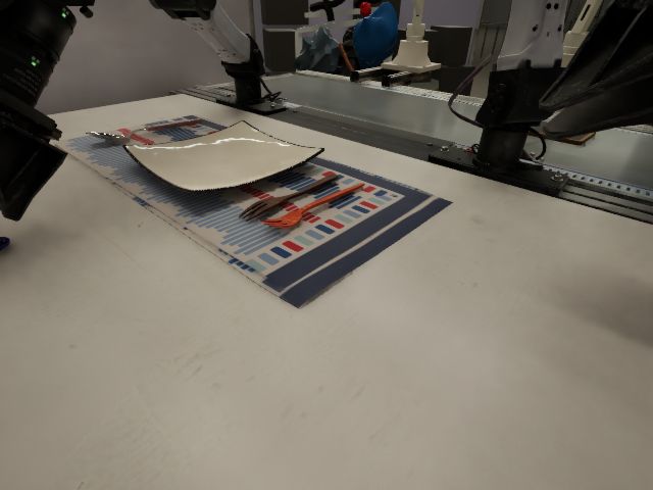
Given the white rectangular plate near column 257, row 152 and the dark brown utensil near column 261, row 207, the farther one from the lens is the white rectangular plate.
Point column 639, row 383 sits 25 cm from the camera.
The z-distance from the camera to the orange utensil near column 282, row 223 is 41 cm.
